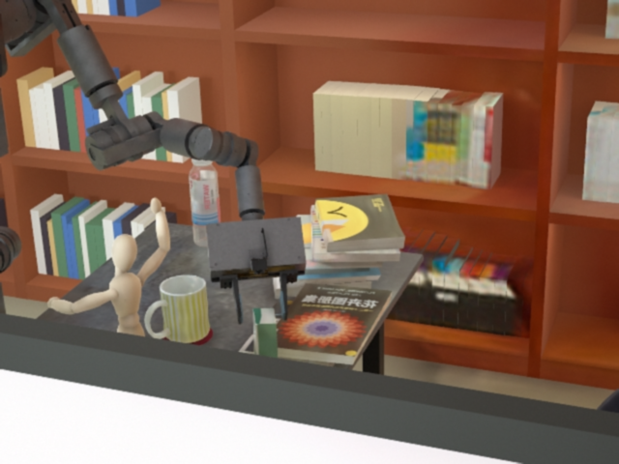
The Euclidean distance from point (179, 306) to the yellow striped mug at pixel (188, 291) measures 0.07 m.
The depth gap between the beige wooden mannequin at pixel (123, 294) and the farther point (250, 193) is 0.48 m.
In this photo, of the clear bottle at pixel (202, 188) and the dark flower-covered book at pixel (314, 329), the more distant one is the clear bottle.
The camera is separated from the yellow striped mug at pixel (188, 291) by 2.03 m.
